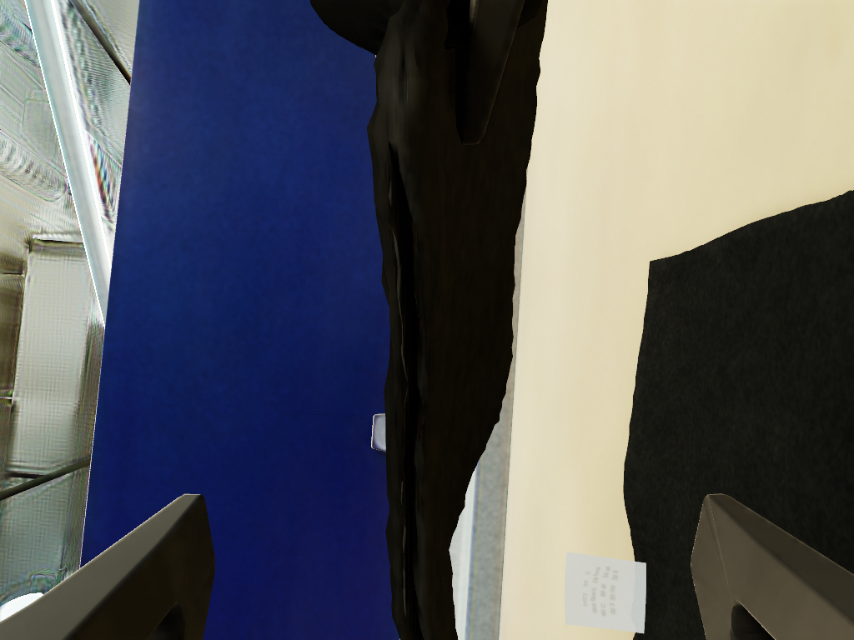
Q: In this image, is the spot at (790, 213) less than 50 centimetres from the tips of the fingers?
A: Yes
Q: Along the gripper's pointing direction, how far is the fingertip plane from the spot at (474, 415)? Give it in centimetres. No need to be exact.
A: The spot at (474, 415): 11 centimetres.
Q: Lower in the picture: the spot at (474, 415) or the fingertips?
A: In the picture, the fingertips appear lower than the spot at (474, 415).
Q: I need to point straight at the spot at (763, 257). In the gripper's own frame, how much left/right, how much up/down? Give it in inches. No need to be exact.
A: It's 5 inches right and 2 inches down in the gripper's frame.
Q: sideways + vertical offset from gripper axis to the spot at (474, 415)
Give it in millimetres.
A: Go 10 millimetres right and 57 millimetres down.
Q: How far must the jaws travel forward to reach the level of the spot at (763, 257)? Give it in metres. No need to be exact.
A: About 0.21 metres along the axis.
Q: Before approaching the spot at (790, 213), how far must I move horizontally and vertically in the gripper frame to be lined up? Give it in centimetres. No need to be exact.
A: The in-plane displacement from the gripper axis to the spot at (790, 213) amounts to 14 centimetres right and 3 centimetres down.
